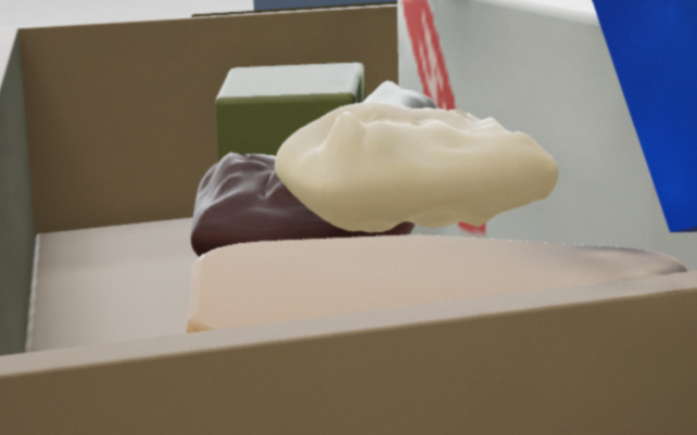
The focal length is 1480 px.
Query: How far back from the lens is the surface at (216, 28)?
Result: 20.2 inches.
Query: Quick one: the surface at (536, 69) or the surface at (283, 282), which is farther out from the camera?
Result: The surface at (536, 69).
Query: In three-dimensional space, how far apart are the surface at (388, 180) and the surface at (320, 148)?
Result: 0.7 inches.
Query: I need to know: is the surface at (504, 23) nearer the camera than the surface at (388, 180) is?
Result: Nope.
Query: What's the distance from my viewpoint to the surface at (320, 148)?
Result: 12.6 inches.
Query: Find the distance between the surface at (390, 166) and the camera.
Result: 12.3 inches.
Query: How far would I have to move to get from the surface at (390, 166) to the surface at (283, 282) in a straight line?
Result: 2.1 inches.
